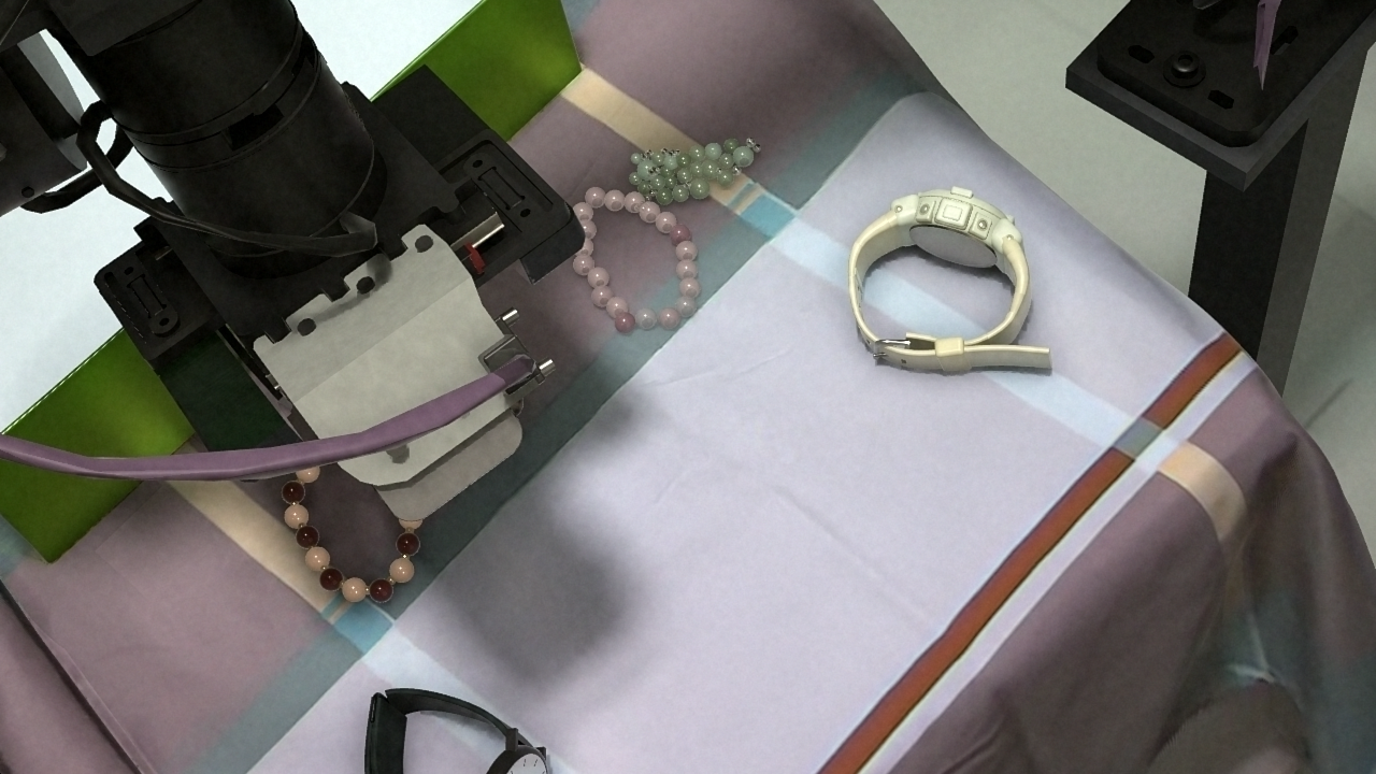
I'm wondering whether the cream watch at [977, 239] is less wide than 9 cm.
yes
